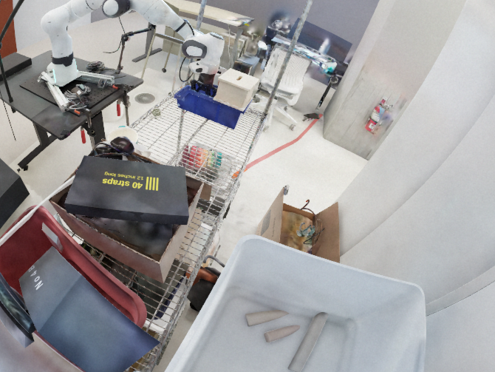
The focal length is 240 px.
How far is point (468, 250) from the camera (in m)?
0.374
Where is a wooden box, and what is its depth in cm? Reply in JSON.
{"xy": [230, 86], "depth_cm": 97.3}
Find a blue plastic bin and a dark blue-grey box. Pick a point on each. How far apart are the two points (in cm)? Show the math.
Blue plastic bin: at (211, 109), depth ≈ 108.9 cm
Dark blue-grey box: at (103, 350), depth ≈ 22.3 cm
Gap in the image plane ≈ 52.5 cm
Depth gap = 108.9 - 22.3 = 86.6 cm
Total distance = √(gap in the image plane² + depth gap²) = √(52.5² + 86.6²) = 101.3 cm
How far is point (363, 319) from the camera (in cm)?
45.3
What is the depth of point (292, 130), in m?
2.662
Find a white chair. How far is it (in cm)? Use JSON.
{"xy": [296, 62], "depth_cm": 205.6}
